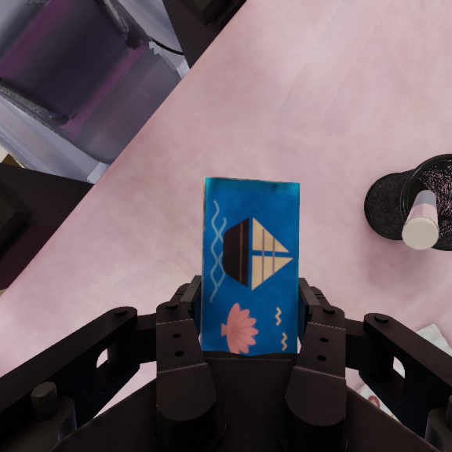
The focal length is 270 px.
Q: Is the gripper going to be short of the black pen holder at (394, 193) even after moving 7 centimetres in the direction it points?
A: yes
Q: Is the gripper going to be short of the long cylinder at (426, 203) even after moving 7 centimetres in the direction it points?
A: yes
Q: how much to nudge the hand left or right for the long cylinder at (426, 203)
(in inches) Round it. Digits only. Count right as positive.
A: +6
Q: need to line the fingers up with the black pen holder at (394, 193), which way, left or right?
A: right
